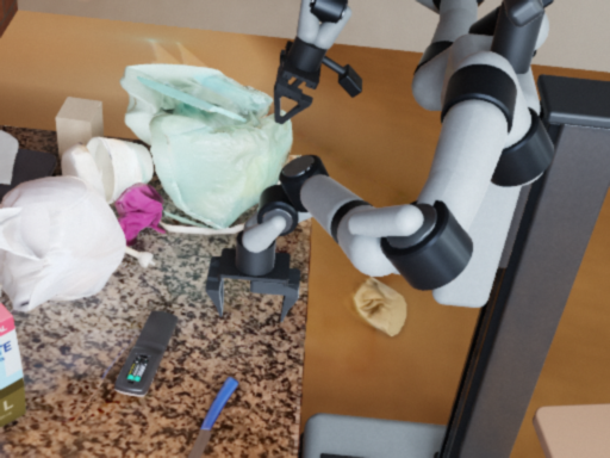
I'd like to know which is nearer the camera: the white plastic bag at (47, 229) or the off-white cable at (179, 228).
the white plastic bag
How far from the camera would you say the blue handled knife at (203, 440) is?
around 4.6ft
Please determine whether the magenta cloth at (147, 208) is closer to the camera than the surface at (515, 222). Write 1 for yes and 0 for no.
0
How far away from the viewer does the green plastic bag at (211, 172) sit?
around 5.5ft
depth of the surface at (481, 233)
around 4.7ft
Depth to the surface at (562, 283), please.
around 5.1ft
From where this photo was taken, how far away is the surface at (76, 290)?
around 5.2ft
